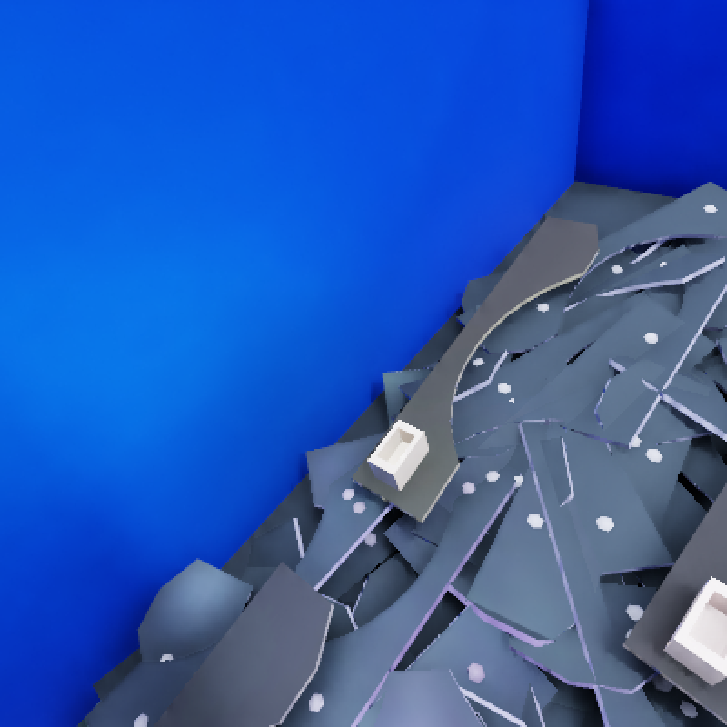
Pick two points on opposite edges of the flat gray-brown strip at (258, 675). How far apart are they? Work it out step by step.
Real size ≈ 1.1 cm
Endpoints: (218, 643), (294, 703)
Apparent size = √((294 - 218)² + (703 - 643)²) = 97 px
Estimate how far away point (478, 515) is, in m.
0.06
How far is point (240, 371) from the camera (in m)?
0.06
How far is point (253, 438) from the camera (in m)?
0.07
